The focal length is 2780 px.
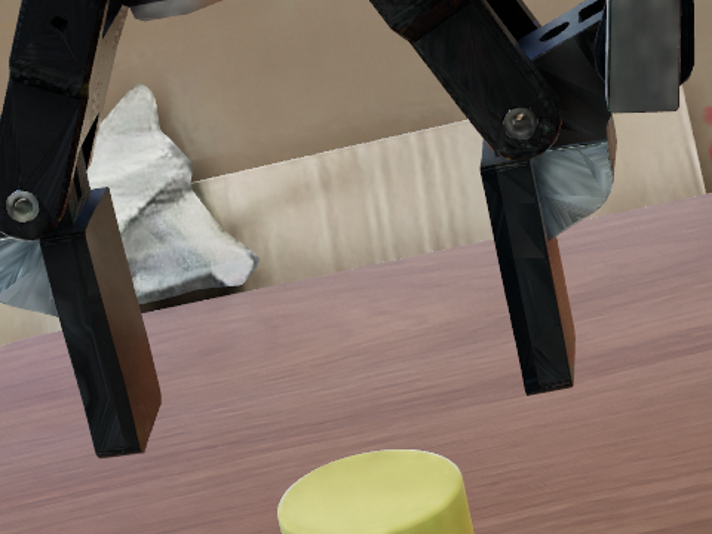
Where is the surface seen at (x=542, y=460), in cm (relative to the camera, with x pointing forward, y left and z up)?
(57.6, -3.9, -4.0)

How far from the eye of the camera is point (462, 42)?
15.49 inches

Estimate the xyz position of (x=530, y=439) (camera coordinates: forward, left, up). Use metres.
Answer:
(0.586, -0.037, -0.036)

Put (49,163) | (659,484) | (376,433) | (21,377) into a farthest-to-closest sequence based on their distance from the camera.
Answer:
(21,377), (376,433), (659,484), (49,163)

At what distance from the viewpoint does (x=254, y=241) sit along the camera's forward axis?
71.5 centimetres

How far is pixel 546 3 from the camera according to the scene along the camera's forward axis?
2.343 feet

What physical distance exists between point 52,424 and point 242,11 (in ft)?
0.429

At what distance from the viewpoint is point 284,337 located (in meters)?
0.663

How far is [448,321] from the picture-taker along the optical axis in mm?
653

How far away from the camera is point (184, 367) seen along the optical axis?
658 mm

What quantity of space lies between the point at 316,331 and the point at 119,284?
23.6cm

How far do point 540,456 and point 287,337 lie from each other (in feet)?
0.339

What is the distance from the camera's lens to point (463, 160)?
714mm

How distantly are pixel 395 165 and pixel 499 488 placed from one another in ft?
0.535

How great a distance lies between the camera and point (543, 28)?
411 millimetres

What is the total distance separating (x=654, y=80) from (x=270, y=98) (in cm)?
33.2

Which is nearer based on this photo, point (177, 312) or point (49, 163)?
point (49, 163)

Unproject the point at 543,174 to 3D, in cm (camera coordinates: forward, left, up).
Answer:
(40.6, -2.7, 1.4)

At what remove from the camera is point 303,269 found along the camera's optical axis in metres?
0.716

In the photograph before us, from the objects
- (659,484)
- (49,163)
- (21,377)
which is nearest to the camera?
(49,163)

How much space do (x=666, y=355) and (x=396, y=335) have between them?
0.070 metres

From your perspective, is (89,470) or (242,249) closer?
(89,470)

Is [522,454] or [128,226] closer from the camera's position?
[522,454]
